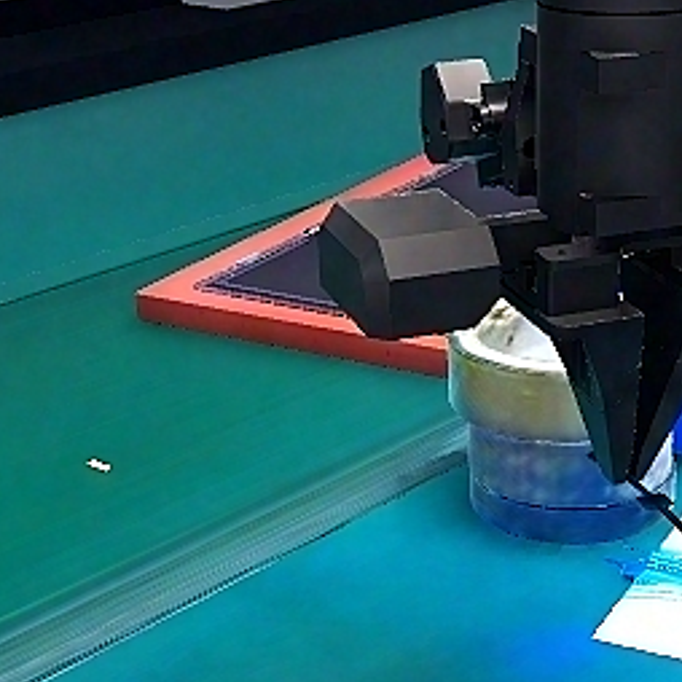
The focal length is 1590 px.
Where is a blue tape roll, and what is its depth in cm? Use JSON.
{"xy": [538, 522], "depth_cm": 74.2}
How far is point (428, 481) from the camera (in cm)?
81.0
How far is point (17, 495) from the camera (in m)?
0.824
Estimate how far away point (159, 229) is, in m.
1.228
